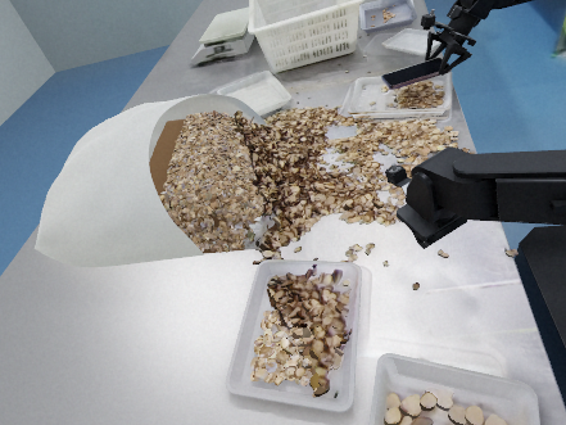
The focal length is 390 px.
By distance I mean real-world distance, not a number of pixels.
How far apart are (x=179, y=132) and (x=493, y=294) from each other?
2.675ft

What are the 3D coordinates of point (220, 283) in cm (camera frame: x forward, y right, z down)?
(83.0, -13.6, 15.0)

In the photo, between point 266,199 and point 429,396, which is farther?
point 266,199

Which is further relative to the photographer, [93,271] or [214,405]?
[93,271]

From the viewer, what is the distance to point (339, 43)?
1.382 metres

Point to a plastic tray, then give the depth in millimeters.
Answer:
(363, 108), 1168 millimeters

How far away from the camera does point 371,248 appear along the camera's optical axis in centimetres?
81.0

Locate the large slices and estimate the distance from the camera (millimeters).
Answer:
(444, 398), 594 millimeters

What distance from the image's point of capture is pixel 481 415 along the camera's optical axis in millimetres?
569

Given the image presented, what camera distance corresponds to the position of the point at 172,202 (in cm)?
89.0

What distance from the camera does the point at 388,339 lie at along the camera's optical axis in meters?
0.677

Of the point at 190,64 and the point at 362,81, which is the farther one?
the point at 190,64

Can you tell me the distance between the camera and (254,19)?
138.4 cm

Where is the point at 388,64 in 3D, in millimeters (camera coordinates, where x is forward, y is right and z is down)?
(1318, 341, -486)

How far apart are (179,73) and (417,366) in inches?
59.67

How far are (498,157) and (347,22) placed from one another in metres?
1.002

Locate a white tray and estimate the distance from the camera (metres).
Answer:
[286, 394], 0.633 metres

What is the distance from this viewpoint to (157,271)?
89.1 centimetres

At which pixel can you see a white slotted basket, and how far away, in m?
(327, 22), 1.319 m

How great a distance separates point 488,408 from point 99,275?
2.674 feet

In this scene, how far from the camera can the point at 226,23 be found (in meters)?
1.686
